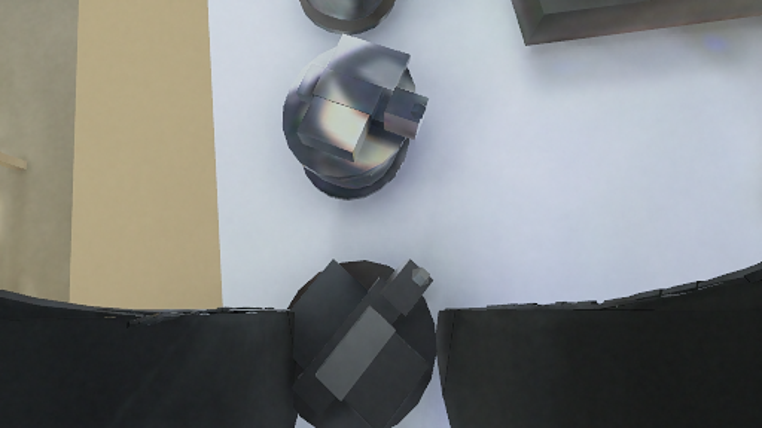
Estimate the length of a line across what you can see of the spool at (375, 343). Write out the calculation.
Actual size ≈ 2.8 cm
Edges: (294, 343), (436, 343)
Size in pixels = 436 − 294 = 142 px
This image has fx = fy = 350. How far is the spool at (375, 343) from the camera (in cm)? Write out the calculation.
Depth = focal length × actual size / size in pixels = 350 × 2.8 / 142 = 6.9 cm
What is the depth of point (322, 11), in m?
0.108
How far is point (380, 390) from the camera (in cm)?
6.4
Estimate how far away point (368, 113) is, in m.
0.077
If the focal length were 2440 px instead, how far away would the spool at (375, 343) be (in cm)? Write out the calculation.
Depth = focal length × actual size / size in pixels = 2440 × 2.8 / 142 = 48.1 cm
